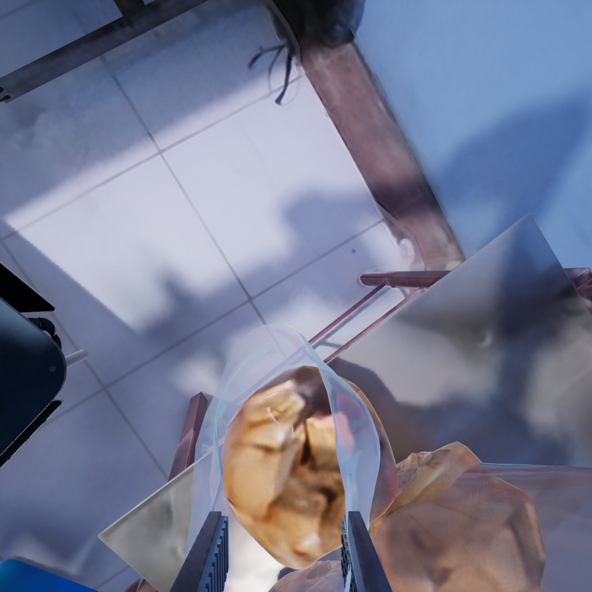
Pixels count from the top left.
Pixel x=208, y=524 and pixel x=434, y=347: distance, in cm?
25.7 cm

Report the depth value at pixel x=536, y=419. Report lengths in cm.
35.0 cm

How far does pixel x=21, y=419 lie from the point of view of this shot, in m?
0.598 m

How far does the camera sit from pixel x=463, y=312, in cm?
33.5 cm

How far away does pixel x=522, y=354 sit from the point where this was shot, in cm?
34.5 cm

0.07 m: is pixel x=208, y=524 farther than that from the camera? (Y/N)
Y

